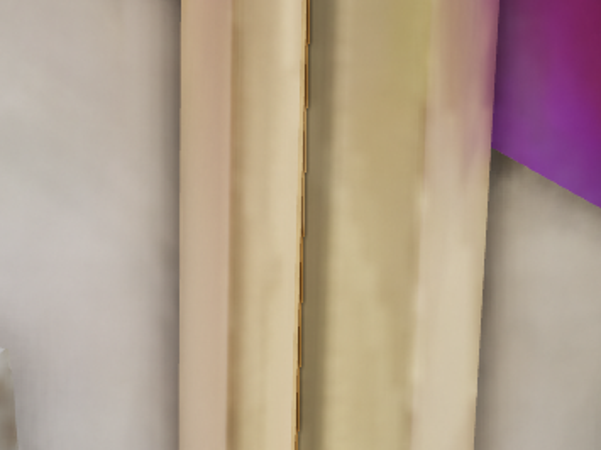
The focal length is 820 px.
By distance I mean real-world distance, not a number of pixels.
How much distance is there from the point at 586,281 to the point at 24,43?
6.7 cm

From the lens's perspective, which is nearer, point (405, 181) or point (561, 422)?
point (405, 181)

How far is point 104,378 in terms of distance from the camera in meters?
0.094

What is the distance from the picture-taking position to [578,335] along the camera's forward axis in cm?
9.0

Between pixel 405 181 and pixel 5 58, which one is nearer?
pixel 405 181

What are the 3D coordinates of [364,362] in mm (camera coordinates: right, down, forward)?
(6, 12, 70)

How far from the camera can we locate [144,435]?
9.4 centimetres

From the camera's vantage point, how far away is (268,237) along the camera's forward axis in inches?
2.74

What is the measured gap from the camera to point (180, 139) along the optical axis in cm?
9.1

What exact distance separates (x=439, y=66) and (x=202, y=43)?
2.3cm

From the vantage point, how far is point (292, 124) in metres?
0.069

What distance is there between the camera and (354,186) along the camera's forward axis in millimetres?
69

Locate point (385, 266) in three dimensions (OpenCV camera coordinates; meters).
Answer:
(0.007, 0.004, 0.069)

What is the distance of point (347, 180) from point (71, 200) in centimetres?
3.8

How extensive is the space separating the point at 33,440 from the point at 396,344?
0.160 ft

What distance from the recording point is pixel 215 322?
2.96 inches

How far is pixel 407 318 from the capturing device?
0.069m

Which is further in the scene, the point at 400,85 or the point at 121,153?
the point at 121,153

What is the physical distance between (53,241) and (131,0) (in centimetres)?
2.8

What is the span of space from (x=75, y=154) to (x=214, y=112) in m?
0.025

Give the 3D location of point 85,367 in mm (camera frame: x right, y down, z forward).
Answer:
(-25, 16, 94)
